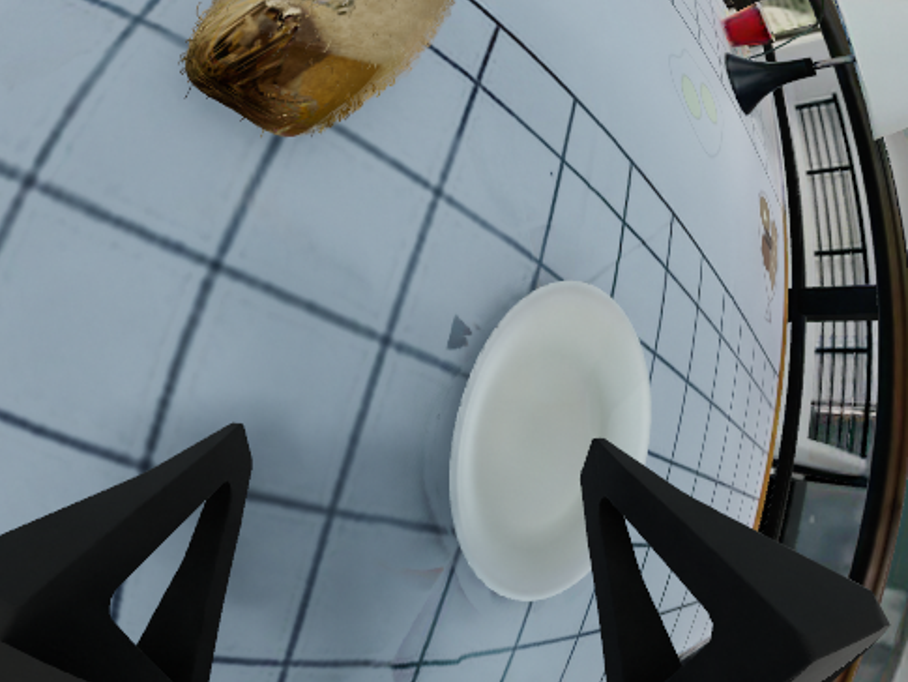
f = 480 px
* **jaw tip to the point at [347, 0] distance (cm):** 13
* **end effector to the white plate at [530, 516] axial (cm):** 7
* **shift to point the gripper at the white plate (cm; count right and down as positive):** (5, 11)
* **gripper move toward the point at [298, 117] (cm; use signs: + is right and down and forward):** (-4, -7, 6)
* **hand lateral shift for the point at [571, 467] (cm; positive means right):** 8
* **Aim at the point at [571, 467] image vertical direction:** down
* **forward gap from the gripper tips along the tool axis to the point at [571, 467] (cm):** 9
